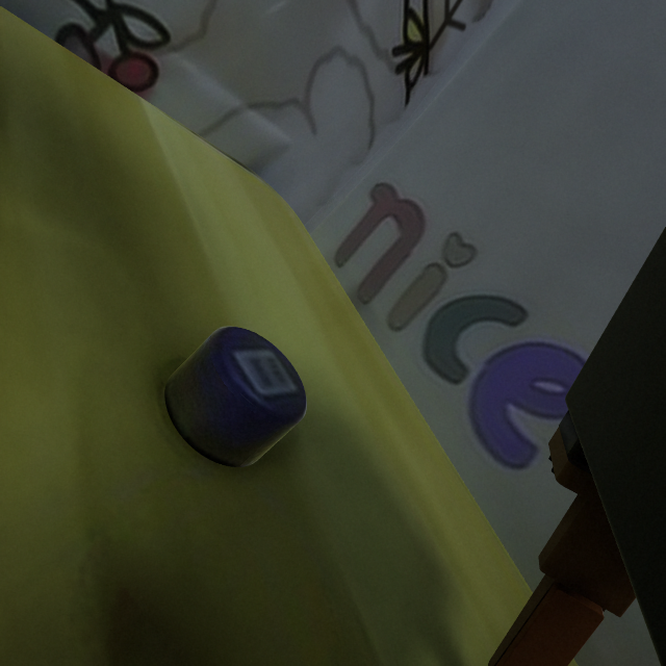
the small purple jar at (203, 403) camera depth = 5.0 inches
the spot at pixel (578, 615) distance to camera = 4.9 inches
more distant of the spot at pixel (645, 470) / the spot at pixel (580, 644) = the spot at pixel (580, 644)
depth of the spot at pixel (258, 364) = 5.5 inches
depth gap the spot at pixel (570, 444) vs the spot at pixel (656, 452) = 2.1 inches
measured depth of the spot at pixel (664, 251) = 4.6 inches
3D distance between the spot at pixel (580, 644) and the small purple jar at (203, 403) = 4.4 inches
